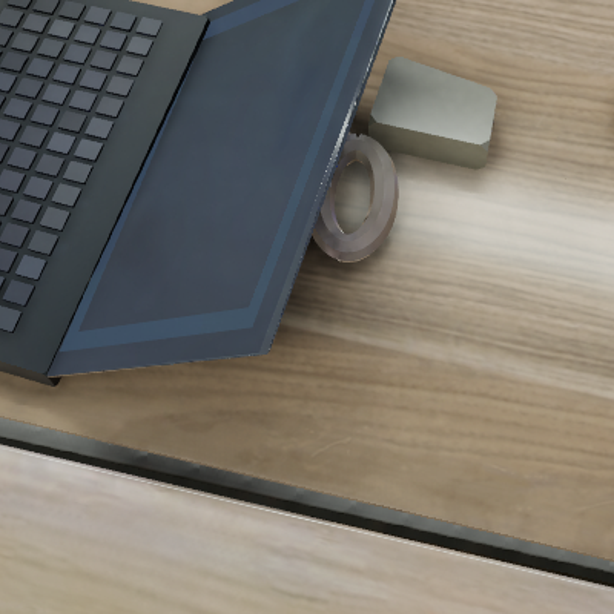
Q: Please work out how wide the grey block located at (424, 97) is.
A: 2.7 inches
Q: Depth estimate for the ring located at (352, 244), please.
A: 20.8 inches
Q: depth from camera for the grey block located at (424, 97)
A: 22.1 inches
